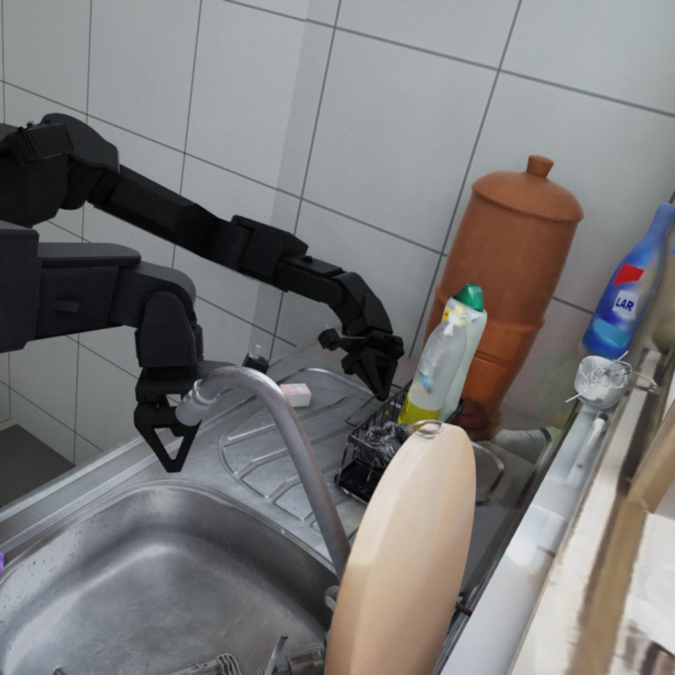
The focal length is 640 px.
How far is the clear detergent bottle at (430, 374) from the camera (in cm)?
92.6
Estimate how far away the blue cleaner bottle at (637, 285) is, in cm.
83.9
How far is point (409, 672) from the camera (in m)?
0.46
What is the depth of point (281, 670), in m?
0.54
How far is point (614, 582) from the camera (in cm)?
48.0
